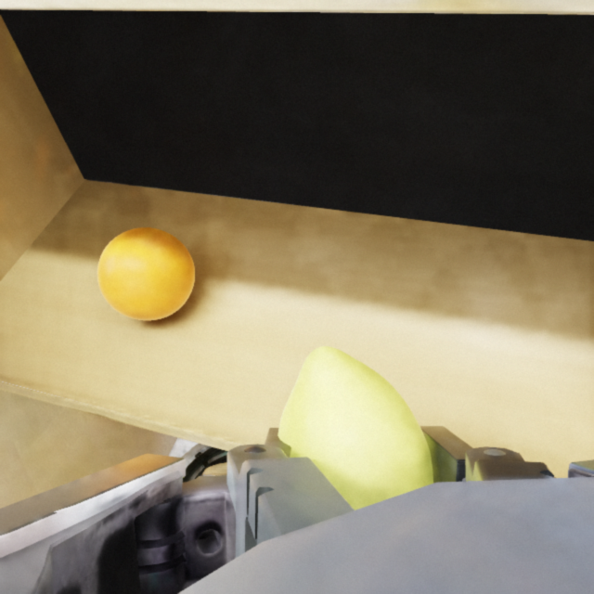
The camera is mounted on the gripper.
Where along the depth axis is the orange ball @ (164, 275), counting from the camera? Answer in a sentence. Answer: The orange ball @ (164, 275) lies at roughly 26.2 cm from the camera.
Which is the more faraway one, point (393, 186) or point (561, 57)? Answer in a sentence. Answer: Given point (393, 186) and point (561, 57), the farther one from the lens is point (393, 186).
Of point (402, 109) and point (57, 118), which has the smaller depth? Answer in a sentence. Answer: In the comparison between point (402, 109) and point (57, 118), the closer to the camera is point (402, 109).
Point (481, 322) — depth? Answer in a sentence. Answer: Judging by eye, point (481, 322) is 26.1 cm from the camera.
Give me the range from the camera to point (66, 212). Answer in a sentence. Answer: Point (66, 212) has a depth from the camera of 35.5 cm.
